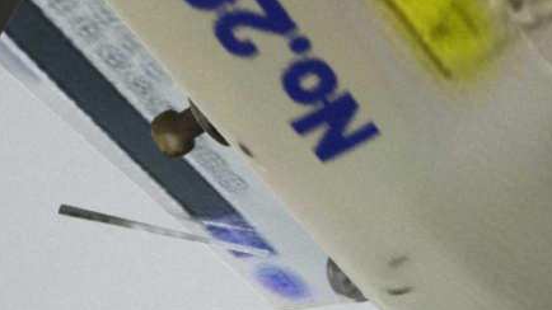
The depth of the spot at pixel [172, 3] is 0.20 m.
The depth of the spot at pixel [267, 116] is 0.22 m.
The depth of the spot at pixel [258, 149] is 0.23 m.
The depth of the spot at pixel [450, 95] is 0.22 m.
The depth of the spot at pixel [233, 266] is 0.38 m.
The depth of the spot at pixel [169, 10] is 0.20 m.
